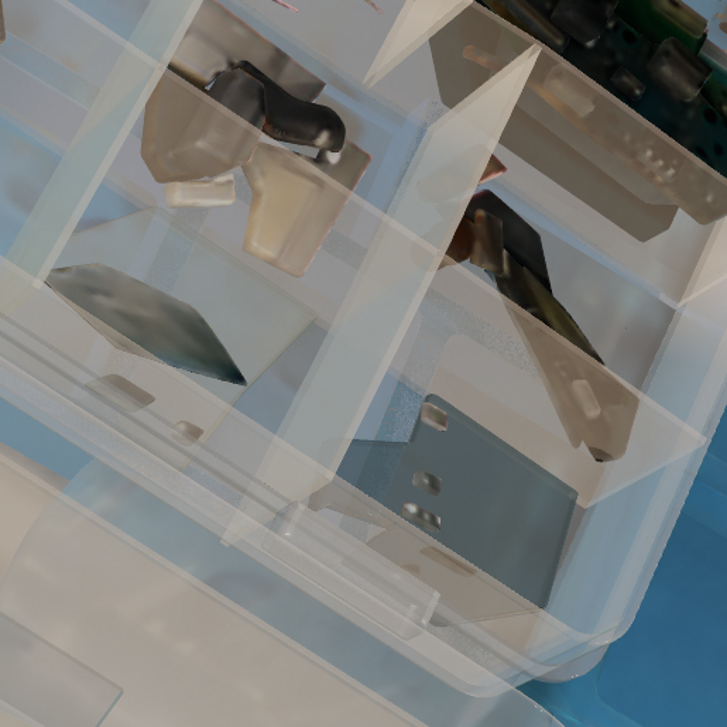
* **range to the spot at (572,52):** 49.6 cm.
* **the spot at (689,678) z distance from camera:** 51.0 cm.
* **depth reading for the small black component seen at (285,127):** 48.5 cm.
